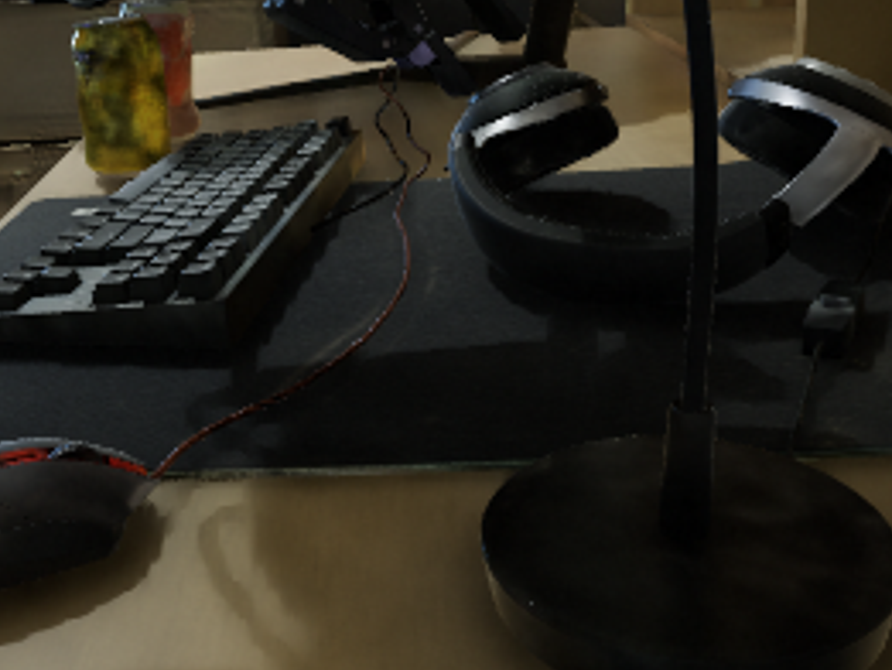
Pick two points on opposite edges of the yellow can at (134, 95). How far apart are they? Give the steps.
Real size ≈ 6.7 cm
Edge pixels: (79, 102), (167, 91)
Apparent size = √((167 - 79)² + (102 - 91)²) = 89 px
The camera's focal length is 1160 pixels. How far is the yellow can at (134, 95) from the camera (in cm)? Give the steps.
Distance from the camera = focal length × real size / apparent size = 1160 × 6.7 / 89 = 87.3 cm
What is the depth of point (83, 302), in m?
0.552
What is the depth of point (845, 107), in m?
0.581
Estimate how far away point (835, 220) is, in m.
0.652
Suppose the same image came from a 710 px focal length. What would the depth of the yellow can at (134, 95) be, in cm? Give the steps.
Distance from the camera = focal length × real size / apparent size = 710 × 6.7 / 89 = 53.4 cm
